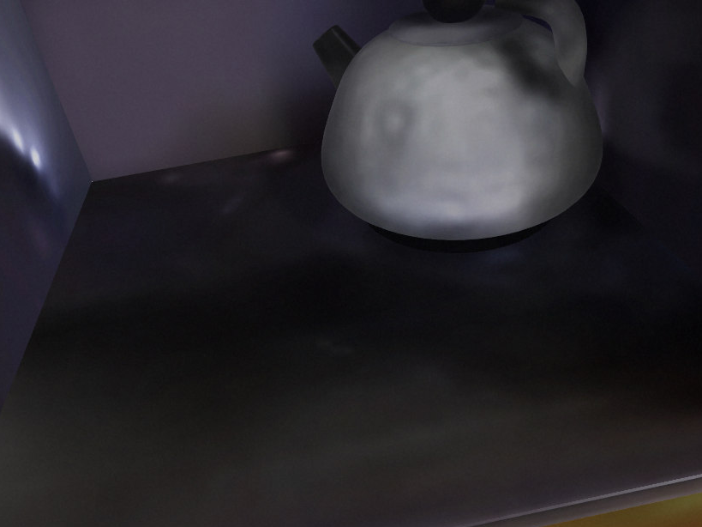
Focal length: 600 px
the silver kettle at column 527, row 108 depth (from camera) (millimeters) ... 234
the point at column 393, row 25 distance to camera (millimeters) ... 268
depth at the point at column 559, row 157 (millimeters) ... 242
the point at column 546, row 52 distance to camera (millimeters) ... 244
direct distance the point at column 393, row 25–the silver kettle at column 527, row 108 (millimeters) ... 77
